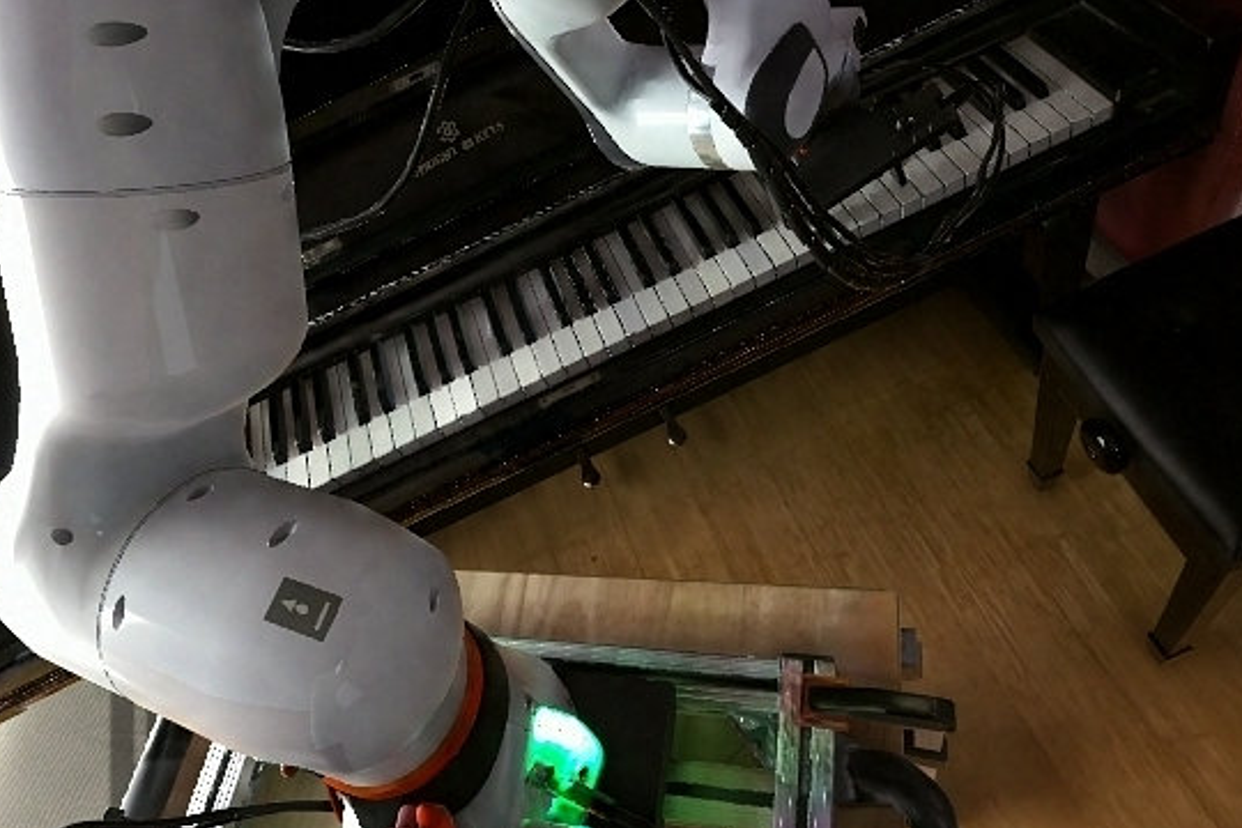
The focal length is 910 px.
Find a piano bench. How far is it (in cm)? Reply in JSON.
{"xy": [1167, 387], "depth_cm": 100.0}
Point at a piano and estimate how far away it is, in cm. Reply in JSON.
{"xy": [1135, 40], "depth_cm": 95.0}
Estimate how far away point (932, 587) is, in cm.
142.3
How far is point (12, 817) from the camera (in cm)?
163.6
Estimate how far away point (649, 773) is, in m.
0.635
